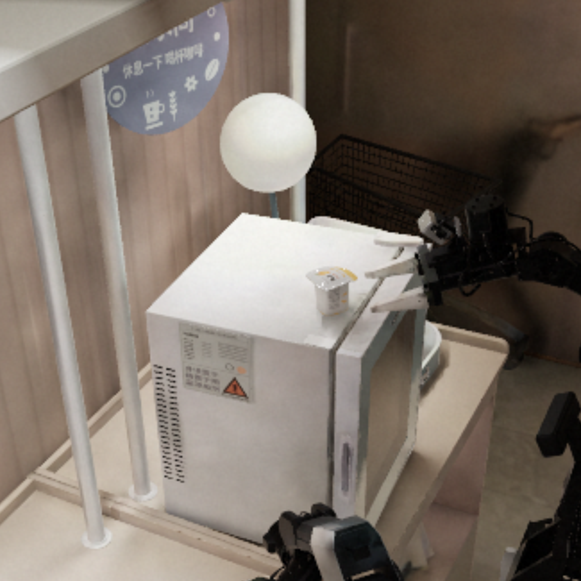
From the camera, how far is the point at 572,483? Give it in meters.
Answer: 1.26
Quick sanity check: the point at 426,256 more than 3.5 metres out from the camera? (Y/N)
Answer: N.
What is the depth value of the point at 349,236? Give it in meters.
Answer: 1.83
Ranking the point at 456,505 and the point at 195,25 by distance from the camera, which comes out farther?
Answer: point at 456,505
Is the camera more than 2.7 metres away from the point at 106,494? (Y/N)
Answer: N.
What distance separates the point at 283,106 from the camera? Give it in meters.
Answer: 2.05
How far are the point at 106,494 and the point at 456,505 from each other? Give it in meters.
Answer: 1.07
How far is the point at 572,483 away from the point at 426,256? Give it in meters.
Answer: 0.45
